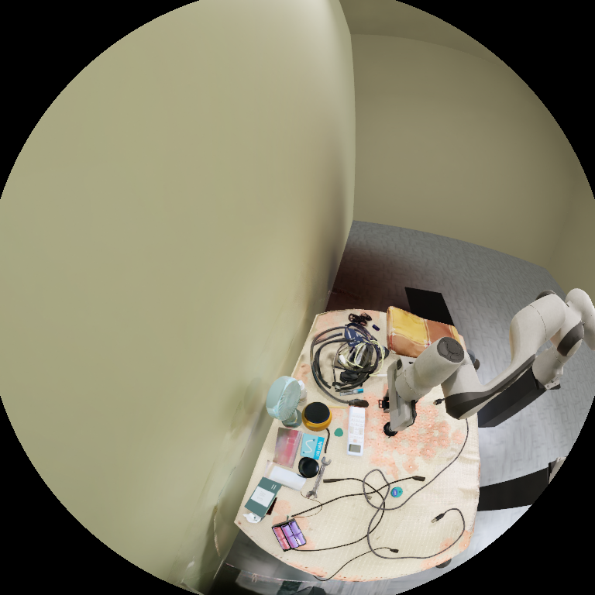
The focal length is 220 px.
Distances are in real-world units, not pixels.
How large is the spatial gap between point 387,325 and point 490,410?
85.5 cm

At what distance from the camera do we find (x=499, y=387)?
0.946 feet

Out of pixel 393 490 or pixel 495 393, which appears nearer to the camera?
pixel 495 393

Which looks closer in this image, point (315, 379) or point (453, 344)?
point (453, 344)

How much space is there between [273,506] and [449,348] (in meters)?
0.554

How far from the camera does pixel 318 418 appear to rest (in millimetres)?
500

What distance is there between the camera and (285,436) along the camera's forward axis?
1.625 ft

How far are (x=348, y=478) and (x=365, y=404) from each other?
0.225 m

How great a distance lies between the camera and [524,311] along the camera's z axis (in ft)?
1.020

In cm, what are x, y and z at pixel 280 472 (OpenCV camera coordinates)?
(-4.3, 45.0, 42.8)

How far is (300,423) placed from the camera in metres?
0.538

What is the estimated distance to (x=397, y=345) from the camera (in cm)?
68.7

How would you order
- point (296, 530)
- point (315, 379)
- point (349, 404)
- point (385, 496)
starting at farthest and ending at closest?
point (315, 379), point (349, 404), point (385, 496), point (296, 530)

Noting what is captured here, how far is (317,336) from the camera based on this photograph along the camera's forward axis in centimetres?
75.9

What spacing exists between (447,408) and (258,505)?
1.620ft

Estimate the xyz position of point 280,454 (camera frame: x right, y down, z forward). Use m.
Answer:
(-0.045, 0.407, 0.456)

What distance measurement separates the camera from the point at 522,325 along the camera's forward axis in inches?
11.87
